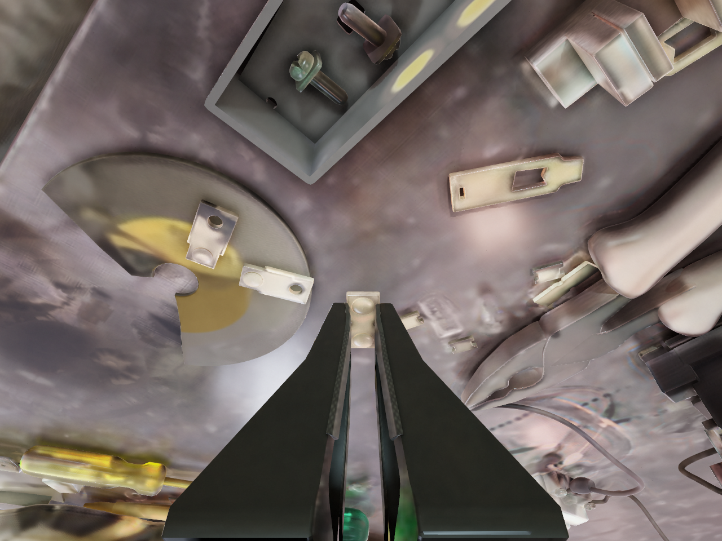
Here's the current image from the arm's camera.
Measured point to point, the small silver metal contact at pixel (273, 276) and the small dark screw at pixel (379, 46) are eighty-six millimetres apart.
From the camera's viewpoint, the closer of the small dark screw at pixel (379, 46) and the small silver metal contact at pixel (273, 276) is the small dark screw.
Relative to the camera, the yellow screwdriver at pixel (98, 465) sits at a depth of two hundred forty-six millimetres.
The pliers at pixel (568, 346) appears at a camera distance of one hundred seventy-one millimetres.
